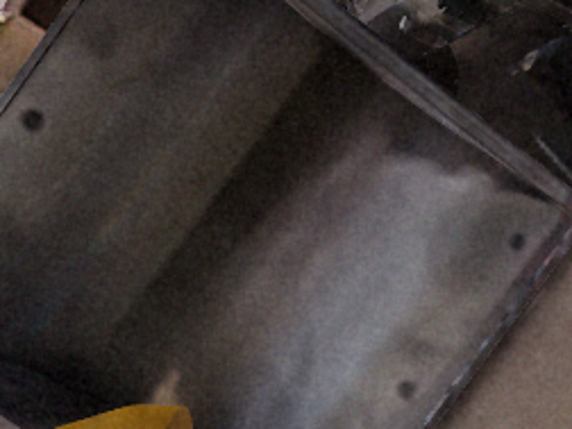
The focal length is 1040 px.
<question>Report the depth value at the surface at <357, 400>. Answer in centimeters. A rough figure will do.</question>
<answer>I'd say 48 cm.</answer>
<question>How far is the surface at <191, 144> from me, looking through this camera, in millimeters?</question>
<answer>About 501 mm.</answer>
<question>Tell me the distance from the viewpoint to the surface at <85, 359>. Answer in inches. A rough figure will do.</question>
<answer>Approximately 21 in.</answer>
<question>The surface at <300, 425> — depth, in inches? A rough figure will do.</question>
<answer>Roughly 19 in.</answer>
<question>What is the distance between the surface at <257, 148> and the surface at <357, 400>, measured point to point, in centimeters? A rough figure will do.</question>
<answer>It comes to 13 cm.</answer>
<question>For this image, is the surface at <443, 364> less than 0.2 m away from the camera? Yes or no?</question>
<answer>No</answer>
